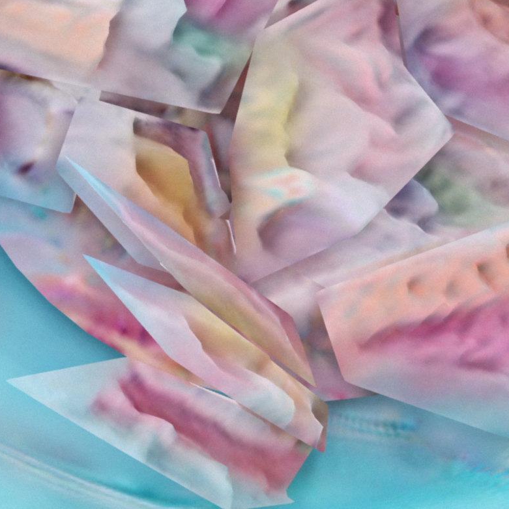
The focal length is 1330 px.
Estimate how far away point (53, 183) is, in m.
0.330
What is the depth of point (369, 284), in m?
0.302
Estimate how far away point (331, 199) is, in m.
0.310
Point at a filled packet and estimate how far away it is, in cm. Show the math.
Location: (365, 133)
Edges: (269, 26), (362, 229)
Span in pixels = sqrt((362 - 269)^2 + (229 - 26)^2) = 223 px
Real span ≈ 5.7 cm
Depth = focal length * real span / span in pixels = 1330 * 5.7 / 223 = 34.0 cm
